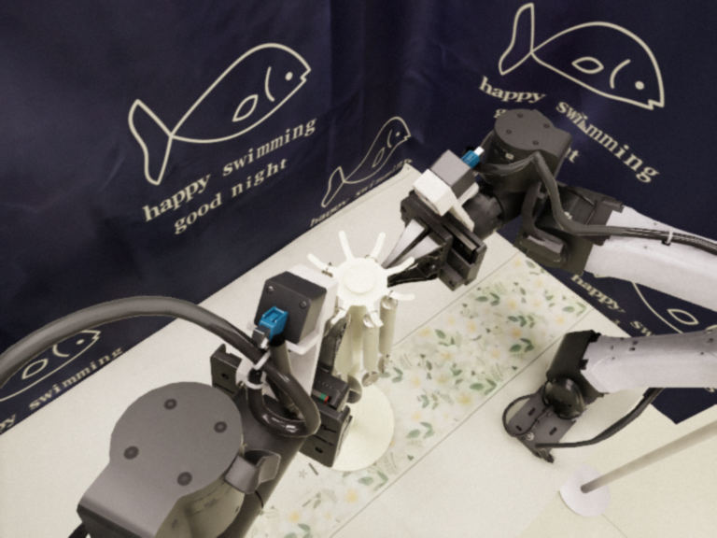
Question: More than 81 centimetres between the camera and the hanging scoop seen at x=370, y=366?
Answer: no

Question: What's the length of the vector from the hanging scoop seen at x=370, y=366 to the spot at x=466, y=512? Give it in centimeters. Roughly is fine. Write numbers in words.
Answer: thirty-five centimetres

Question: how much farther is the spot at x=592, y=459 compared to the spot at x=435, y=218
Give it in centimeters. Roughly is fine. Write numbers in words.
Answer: ninety-eight centimetres

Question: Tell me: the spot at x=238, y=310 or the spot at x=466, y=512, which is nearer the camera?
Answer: the spot at x=466, y=512

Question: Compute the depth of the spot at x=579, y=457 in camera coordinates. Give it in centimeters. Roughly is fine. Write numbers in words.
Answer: seventy-seven centimetres

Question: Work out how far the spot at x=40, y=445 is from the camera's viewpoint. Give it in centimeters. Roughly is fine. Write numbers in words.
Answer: seventy-seven centimetres

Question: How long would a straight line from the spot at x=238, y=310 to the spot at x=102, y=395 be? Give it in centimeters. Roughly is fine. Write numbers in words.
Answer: twenty-five centimetres

